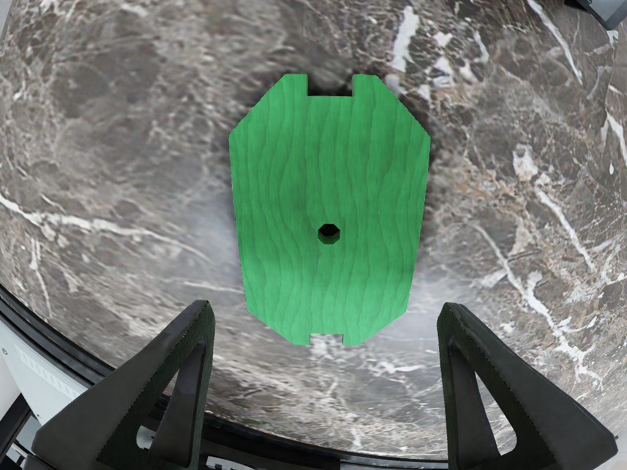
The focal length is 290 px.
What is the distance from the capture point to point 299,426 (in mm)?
178

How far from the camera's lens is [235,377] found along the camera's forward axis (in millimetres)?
157

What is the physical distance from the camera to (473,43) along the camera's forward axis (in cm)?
8.3

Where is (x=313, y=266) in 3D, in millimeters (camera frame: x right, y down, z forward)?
(0, 12, 113)

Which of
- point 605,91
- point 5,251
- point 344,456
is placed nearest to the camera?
point 605,91

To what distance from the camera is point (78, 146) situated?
103 millimetres

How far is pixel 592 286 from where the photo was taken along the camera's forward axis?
0.410ft

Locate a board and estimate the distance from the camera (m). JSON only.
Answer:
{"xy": [276, 167], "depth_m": 0.098}

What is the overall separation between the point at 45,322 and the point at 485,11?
1.083ft

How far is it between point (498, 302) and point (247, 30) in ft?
0.55

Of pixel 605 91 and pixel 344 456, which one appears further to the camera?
pixel 344 456

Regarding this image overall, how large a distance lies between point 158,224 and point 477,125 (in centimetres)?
14.0

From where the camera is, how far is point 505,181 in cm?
10.4

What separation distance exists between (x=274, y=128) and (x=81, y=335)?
19.7 cm

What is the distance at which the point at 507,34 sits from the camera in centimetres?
7.9

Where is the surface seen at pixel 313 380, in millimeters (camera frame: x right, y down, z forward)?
(0, 84, 154)

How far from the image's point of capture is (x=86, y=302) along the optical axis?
14.1 cm
